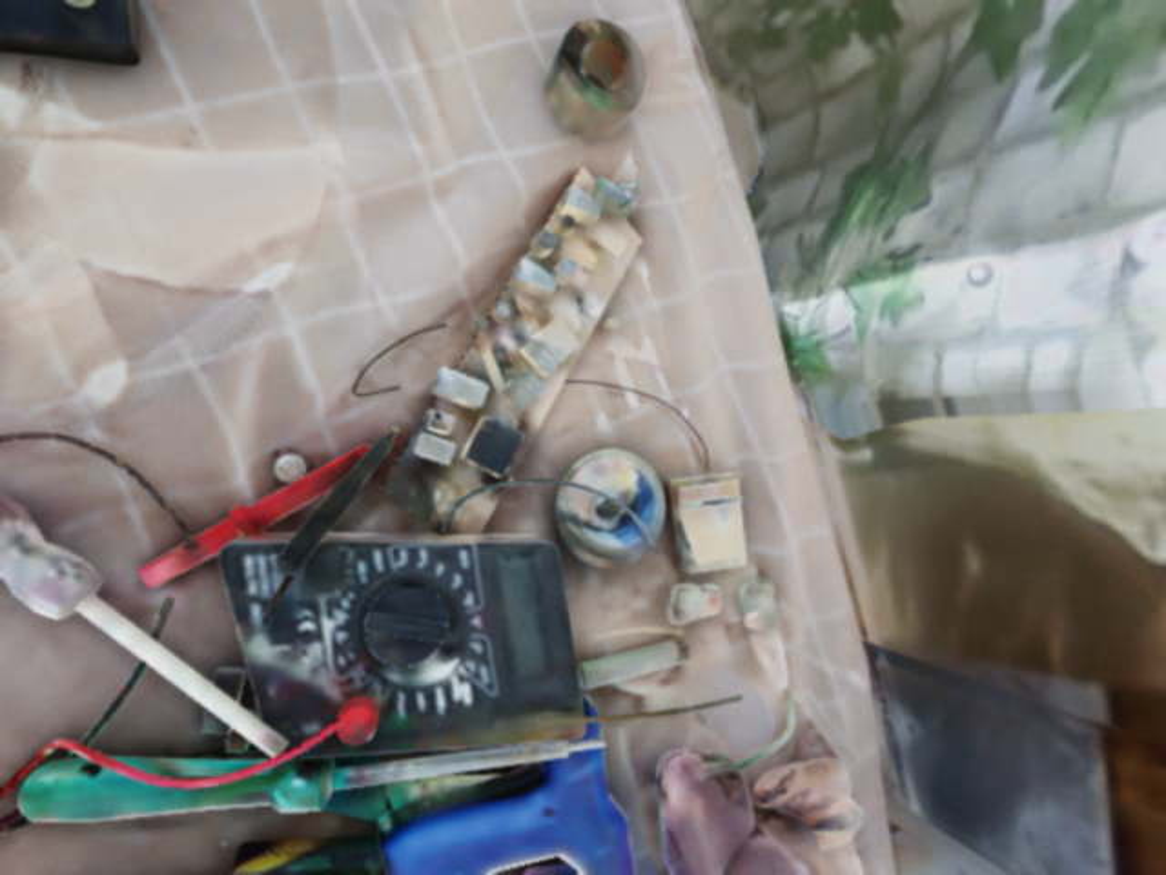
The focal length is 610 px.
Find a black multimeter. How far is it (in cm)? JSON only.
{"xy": [379, 664], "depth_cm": 21.7}
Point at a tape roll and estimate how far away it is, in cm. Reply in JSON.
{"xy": [607, 39], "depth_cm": 26.7}
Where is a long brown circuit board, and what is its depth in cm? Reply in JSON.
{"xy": [527, 358], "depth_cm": 26.5}
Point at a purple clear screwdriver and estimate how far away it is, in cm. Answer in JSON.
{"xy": [24, 566], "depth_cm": 18.7}
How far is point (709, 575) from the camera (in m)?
0.30
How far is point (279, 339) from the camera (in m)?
0.24
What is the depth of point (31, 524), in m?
0.20
